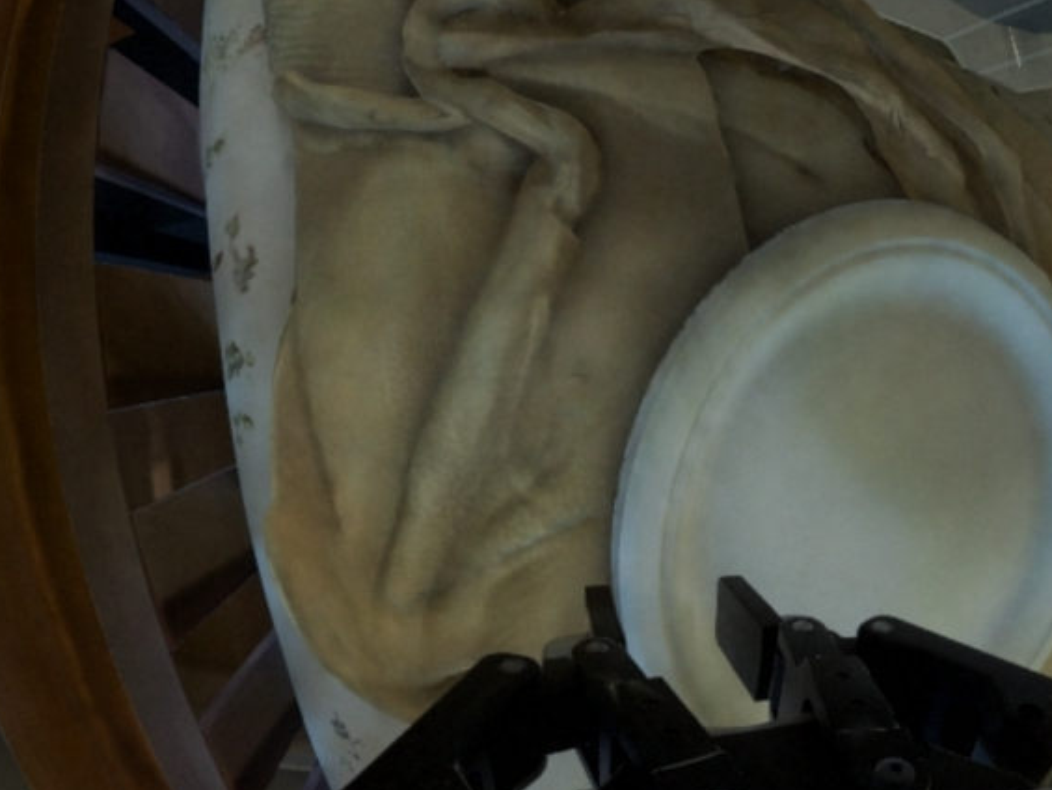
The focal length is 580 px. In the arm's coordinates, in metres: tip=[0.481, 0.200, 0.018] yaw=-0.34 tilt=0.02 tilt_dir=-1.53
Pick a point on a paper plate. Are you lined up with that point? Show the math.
Paper plate: at (801, 230)
Spot straight below the gripper: (649, 589)
Offset right in the picture ≈ 0.055 m
Offset up in the picture ≈ 0.116 m
Picture right, in the arm's axes = (cos(yaw), sin(yaw)) = (cos(-0.34), sin(-0.34)) = (0.943, -0.333)
Picture up, in the arm's axes = (-sin(yaw), cos(yaw)) = (0.333, 0.943)
Move = offset right × picture right + offset up × picture up = 0.055 × (0.943, -0.333) + 0.116 × (0.333, 0.943) = (0.090, 0.091) m
New position = tip + move = (0.481, 0.200) + (0.090, 0.091) = (0.571, 0.291) m
Distance to move = √(0.090² + 0.091²) = 0.128 m
Lined up (within 0.02 m)? 0.128 ≥ 0.02, so no
